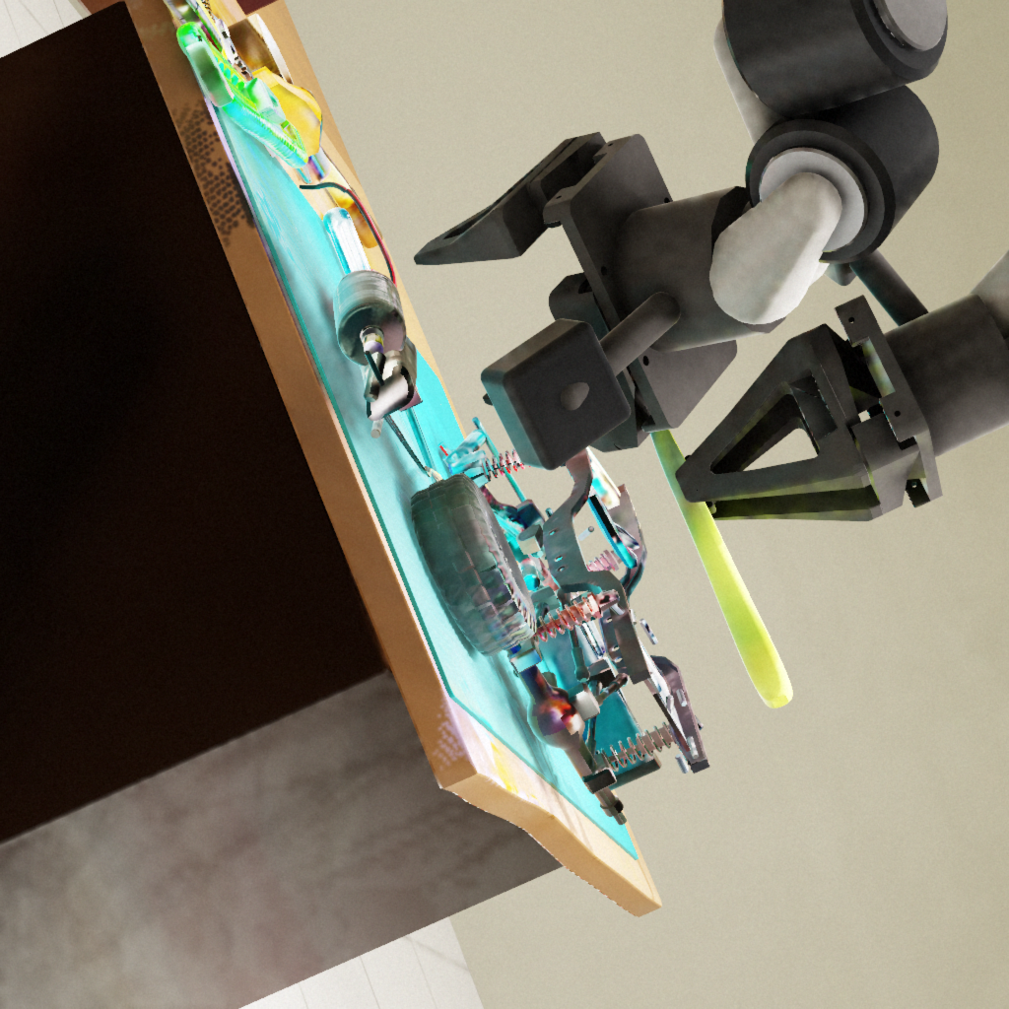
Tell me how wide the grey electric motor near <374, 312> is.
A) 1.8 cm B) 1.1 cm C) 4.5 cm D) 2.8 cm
D
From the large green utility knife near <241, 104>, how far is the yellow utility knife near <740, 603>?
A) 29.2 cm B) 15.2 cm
A
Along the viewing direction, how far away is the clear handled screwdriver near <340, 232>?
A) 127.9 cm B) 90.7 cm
A
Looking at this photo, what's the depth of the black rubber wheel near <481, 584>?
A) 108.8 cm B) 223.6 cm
A
